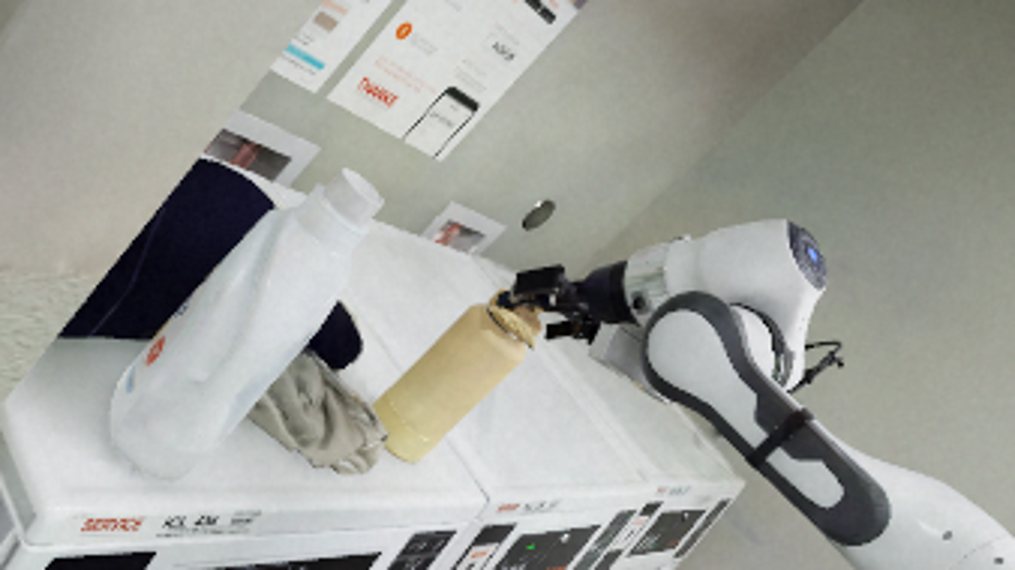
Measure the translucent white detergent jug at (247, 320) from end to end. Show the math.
Real size ≈ 27.4 cm
Edges: (126, 459), (339, 216)
Size in the image = √((339 − 126)² + (459 − 216)²) = 323 px
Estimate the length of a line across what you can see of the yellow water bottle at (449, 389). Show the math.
Real size ≈ 9.0 cm
Edges: (417, 357), (470, 410)
Size in the image = √((470 − 417)² + (410 − 357)²) = 75 px
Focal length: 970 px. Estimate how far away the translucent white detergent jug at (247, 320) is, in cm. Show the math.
Distance from the camera = focal length × real size / size in the image = 970 × 27.4 / 323 = 82.3 cm
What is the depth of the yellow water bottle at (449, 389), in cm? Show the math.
Distance from the camera = focal length × real size / size in the image = 970 × 9.0 / 75 = 116.4 cm
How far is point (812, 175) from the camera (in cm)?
257.1
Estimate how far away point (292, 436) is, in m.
1.018
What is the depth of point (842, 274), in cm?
250.6
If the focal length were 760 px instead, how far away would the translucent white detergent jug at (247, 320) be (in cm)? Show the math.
Distance from the camera = focal length × real size / size in the image = 760 × 27.4 / 323 = 64.5 cm
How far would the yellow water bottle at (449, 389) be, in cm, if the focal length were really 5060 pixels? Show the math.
Distance from the camera = focal length × real size / size in the image = 5060 × 9.0 / 75 = 607.2 cm
